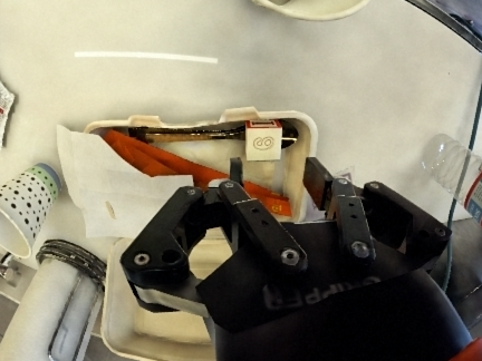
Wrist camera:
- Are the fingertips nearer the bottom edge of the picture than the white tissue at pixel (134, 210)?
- No.
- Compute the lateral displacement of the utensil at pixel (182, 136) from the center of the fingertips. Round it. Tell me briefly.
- 7 centimetres to the left or so.
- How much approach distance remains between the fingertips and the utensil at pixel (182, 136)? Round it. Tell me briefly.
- Something like 7 centimetres.
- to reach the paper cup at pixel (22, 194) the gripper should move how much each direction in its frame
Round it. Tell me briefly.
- That's 26 centimetres to the left, 4 centimetres down and 2 centimetres forward.
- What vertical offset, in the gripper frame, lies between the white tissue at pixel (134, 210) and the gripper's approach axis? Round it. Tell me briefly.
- Looks like 8 centimetres down.
